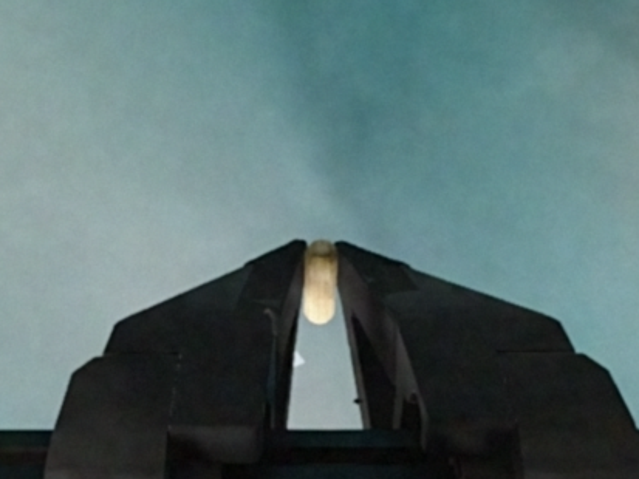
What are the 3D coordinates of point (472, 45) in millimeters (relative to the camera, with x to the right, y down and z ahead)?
(36, -46, 167)

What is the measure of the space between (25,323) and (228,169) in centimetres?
9.0

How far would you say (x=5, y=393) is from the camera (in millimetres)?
231

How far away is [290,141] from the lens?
0.589 ft

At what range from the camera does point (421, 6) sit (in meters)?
0.162

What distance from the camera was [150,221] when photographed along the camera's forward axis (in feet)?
0.632

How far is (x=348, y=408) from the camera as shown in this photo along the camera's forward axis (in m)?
0.235

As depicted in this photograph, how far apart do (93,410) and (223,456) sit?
0.018m

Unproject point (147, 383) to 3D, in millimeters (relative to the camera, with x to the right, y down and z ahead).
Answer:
(-23, 19, 87)

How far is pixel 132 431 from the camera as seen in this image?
0.080 metres

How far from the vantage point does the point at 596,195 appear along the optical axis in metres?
0.189

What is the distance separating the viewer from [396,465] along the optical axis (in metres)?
0.087
